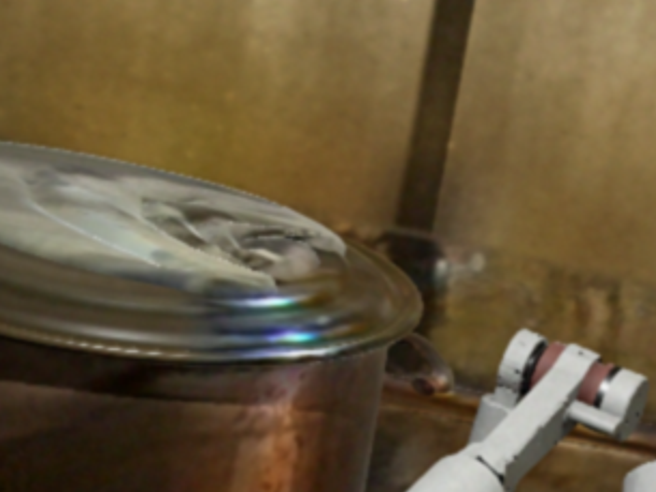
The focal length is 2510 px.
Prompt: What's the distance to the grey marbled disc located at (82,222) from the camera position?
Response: 1.62 m

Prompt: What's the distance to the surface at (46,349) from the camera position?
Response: 1.46 m

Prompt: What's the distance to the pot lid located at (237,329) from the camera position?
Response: 1.51 m

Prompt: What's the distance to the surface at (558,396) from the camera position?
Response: 1.64 m

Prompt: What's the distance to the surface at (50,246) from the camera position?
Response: 1.55 m

